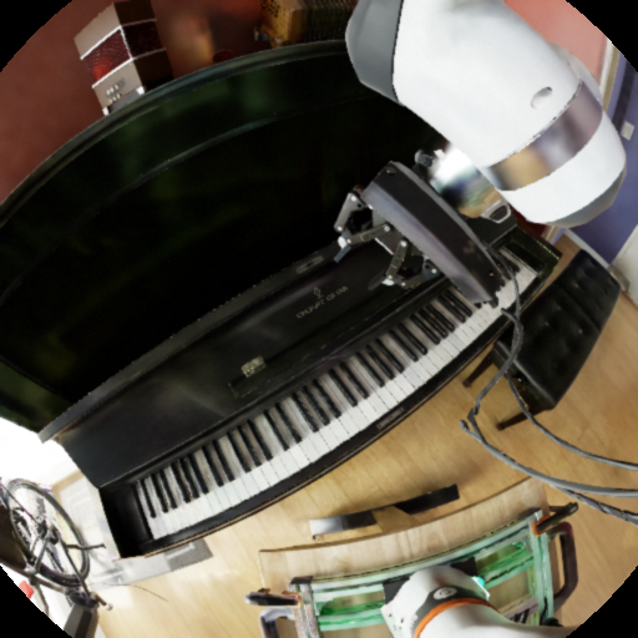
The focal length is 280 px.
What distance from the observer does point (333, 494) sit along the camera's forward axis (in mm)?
1063

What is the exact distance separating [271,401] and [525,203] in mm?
543

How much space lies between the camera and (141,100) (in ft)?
0.570

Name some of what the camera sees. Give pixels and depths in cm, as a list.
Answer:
- black piano (111,429): 42.8 cm

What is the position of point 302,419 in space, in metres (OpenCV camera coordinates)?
(-0.035, 0.206, 0.545)

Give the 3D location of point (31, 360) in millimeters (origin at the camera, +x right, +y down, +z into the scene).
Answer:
(-511, 74, 300)

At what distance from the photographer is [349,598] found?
0.328 metres

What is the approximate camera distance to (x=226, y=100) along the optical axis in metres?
0.252

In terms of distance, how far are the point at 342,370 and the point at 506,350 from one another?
660 millimetres

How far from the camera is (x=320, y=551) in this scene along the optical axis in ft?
1.291

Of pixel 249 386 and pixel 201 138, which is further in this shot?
pixel 249 386

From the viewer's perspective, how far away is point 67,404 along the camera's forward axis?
0.395 meters

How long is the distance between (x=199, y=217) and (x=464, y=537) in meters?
0.723

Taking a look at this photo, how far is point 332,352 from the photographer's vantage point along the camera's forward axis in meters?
0.545

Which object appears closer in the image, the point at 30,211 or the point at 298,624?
the point at 30,211

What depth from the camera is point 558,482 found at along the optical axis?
0.089 metres

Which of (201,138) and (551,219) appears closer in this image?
(551,219)

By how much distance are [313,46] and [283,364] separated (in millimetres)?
491
